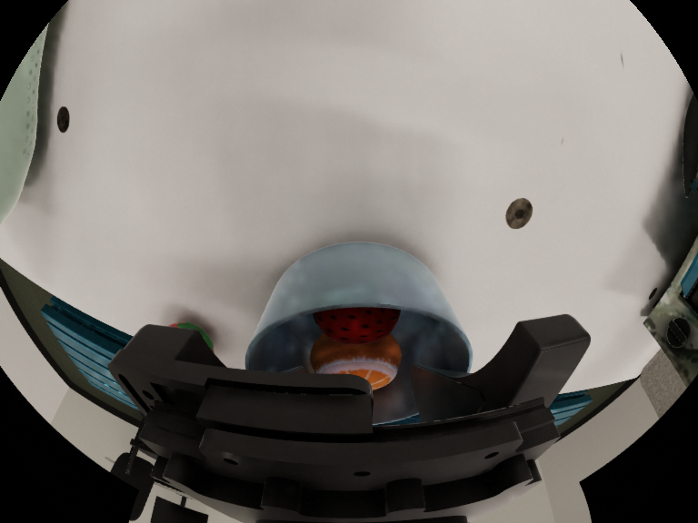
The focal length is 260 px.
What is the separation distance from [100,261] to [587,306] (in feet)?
1.41

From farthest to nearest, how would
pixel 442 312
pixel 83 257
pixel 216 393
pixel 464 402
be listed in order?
1. pixel 83 257
2. pixel 442 312
3. pixel 464 402
4. pixel 216 393

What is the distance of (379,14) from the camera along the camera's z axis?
7.7 cm

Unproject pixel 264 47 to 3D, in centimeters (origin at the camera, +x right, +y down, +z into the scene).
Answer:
(-3.7, -9.4, 8.5)

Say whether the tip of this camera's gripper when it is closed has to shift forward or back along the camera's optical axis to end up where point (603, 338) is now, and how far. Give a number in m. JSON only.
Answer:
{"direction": "forward", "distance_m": 0.054}

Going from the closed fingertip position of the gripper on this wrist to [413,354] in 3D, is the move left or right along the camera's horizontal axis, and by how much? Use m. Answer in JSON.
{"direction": "right", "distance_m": 0.039}

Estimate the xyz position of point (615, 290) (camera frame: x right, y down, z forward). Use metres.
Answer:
(0.264, 0.028, 0.165)

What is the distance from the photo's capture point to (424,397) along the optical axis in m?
0.12

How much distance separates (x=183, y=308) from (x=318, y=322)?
12.1 centimetres

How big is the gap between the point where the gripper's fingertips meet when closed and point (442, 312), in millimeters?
81

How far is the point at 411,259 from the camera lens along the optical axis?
129 mm

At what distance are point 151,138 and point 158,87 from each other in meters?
0.03

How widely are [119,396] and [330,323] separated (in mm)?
513

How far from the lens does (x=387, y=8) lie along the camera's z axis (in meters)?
0.07

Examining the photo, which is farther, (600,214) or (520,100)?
(600,214)

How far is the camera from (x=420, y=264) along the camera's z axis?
13.1 cm

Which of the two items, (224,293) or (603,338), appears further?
(603,338)

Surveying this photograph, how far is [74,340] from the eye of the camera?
0.735ft

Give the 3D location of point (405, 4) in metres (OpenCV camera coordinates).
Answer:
(0.024, -0.111, 0.074)

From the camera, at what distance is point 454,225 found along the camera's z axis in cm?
13.4

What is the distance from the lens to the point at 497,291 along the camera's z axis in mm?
161

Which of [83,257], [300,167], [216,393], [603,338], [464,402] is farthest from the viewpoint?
[603,338]

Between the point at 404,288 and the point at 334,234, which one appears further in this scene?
the point at 334,234

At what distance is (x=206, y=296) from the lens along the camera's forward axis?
0.16m

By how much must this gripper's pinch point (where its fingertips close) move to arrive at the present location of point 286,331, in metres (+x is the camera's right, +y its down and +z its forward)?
(-0.047, -0.022, 0.014)

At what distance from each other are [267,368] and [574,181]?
8.51 inches

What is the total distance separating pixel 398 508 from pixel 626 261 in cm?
27.8
